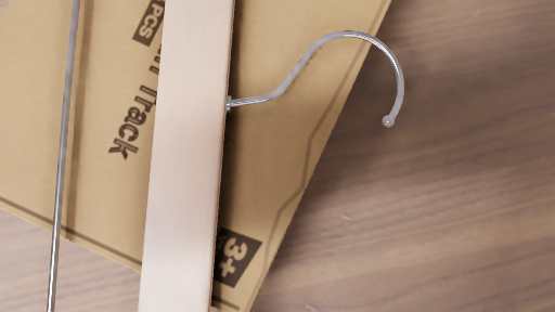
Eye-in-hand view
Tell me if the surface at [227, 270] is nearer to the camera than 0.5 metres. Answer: Yes
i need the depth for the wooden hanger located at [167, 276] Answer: About 0.203 metres
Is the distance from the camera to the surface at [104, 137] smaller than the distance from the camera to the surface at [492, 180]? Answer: Yes
